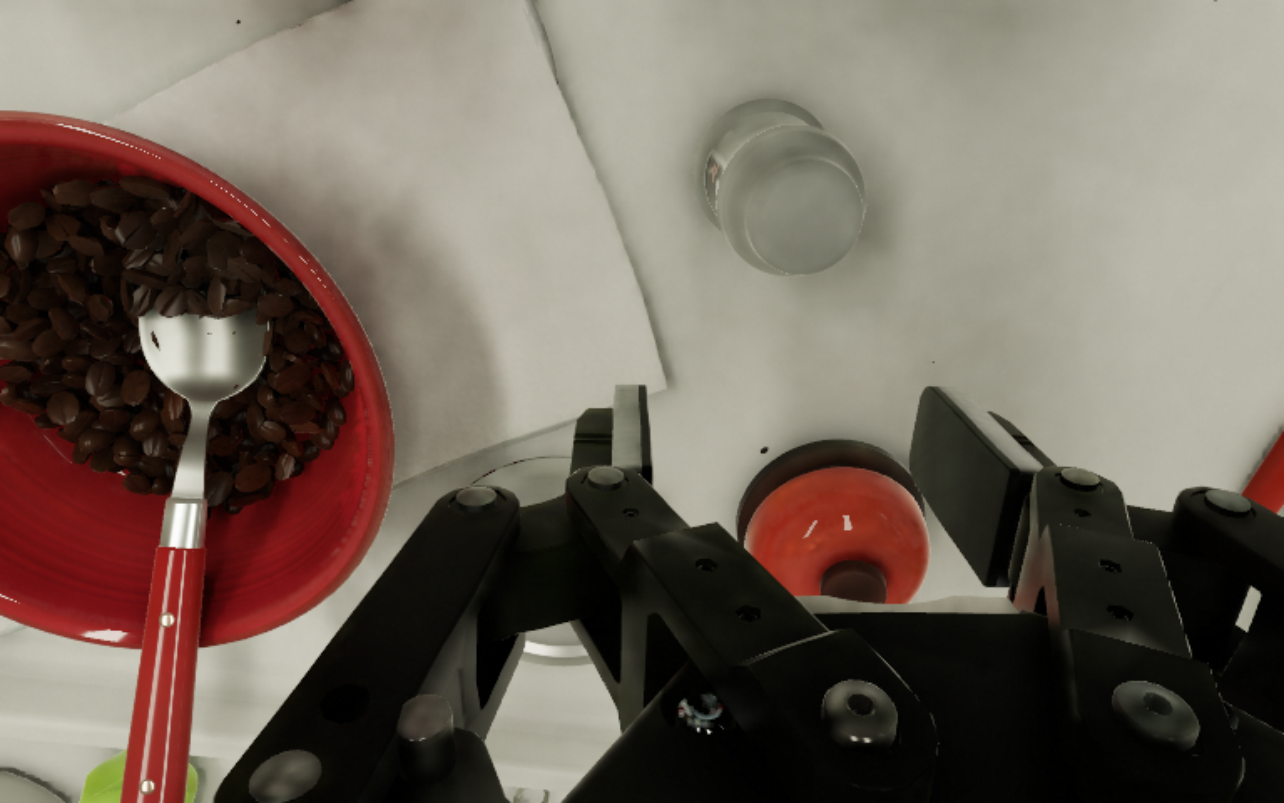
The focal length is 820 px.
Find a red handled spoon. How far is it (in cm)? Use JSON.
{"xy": [152, 768], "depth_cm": 24.6}
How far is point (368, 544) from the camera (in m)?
0.245
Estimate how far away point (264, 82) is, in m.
0.241
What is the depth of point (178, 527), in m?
0.255
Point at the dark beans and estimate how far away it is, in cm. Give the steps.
Position in the image: (293, 372)
Opposite edges: (281, 343), (343, 398)
Span in pixels = √((343 - 281)² + (398 - 343)²) = 83 px
Actual span ≈ 2.7 cm
Distance = focal length · actual span / span in pixels = 820 · 2.7 / 83 = 26.7 cm
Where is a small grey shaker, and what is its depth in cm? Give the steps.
Position in the image: (803, 213)
Opposite edges: (726, 242), (833, 135)
Span in pixels = √((833 - 726)² + (242 - 135)²) = 151 px
Actual span ≈ 3.7 cm
Distance = focal length · actual span / span in pixels = 820 · 3.7 / 151 = 20.1 cm
